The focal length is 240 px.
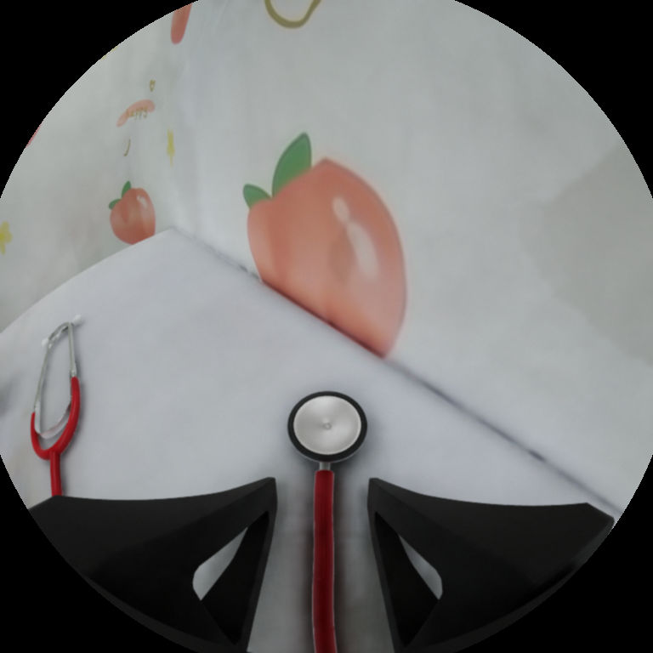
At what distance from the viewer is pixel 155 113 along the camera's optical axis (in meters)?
0.267

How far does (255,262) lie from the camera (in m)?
0.221

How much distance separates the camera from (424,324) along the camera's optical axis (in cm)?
11.6

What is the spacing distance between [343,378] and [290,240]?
101mm

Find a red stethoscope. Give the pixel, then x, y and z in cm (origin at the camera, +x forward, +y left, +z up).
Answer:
(70, 420), at (8.9, 17.6, -6.5)

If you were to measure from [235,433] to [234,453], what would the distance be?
12mm

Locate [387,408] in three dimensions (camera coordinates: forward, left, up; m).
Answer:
(0.123, -0.033, -0.045)

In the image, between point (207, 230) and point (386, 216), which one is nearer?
point (386, 216)

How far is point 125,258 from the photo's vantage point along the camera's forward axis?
33.0 centimetres

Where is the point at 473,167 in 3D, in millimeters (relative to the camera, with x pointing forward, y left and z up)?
(62, -53, 57)

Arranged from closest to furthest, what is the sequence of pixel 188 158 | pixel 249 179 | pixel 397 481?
pixel 397 481 → pixel 249 179 → pixel 188 158

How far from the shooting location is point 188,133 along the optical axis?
0.209 metres

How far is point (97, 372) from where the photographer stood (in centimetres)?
13.3

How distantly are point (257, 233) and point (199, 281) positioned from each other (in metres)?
0.098

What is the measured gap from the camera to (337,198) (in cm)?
11.7

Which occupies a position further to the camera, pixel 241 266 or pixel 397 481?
pixel 241 266

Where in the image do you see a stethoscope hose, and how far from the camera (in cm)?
(324,552), 6.3 cm

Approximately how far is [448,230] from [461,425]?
0.328 feet

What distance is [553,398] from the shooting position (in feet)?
0.237
